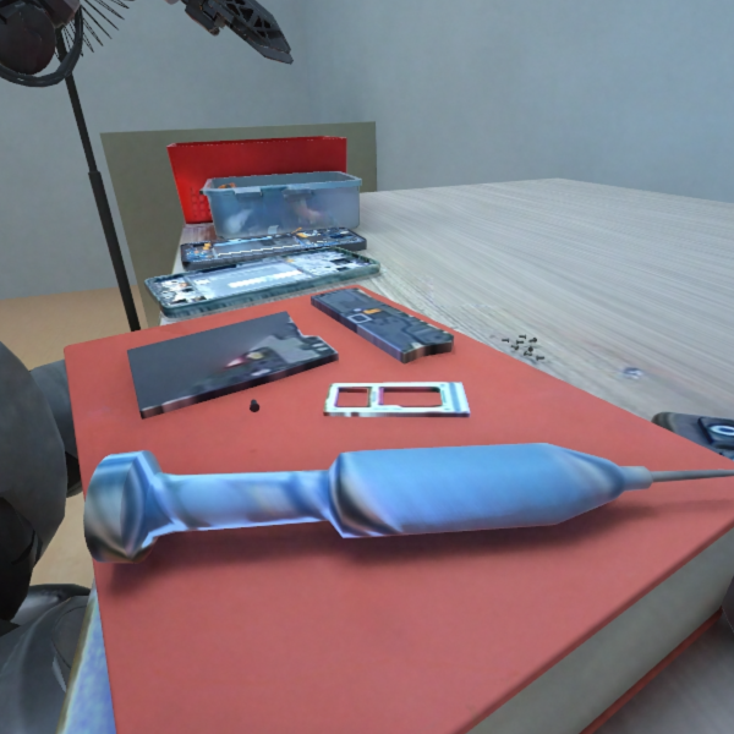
Operator: Judging from the image, how far is the dark phone module at (412, 340) from the silver sim tray at (450, 407)?
A. 6.4 cm
B. 3.7 cm
Robot: B
Operator: Judging from the image, how far is the dark phone cover at (153, 376) from the blue screwdriver at (502, 488)?
A. 10.2 cm
B. 5.5 cm
Robot: A
Operator: Judging from the image, how far is pixel (394, 75) from pixel (445, 376)?
A. 166.1 cm
B. 266.7 cm
Robot: A
Operator: Judging from the image, how far is pixel (181, 541) from pixel (530, 405)?
A. 12.0 cm
B. 6.0 cm
C. 4.2 cm
D. 8.5 cm
Robot: D
Operator: Judging from the image, how far is pixel (288, 47) from pixel (518, 551)?
A. 35.8 cm
B. 52.8 cm
Robot: B
Operator: which one closer to camera, the dark phone module at (412, 340) or the silver sim tray at (450, 407)?
A. the dark phone module
B. the silver sim tray
Robot: B
Operator: camera to the blue screwdriver at (502, 488) distance pls
A. 7.8 cm
B. 33.0 cm
C. 16.1 cm
D. 67.9 cm
Robot: A
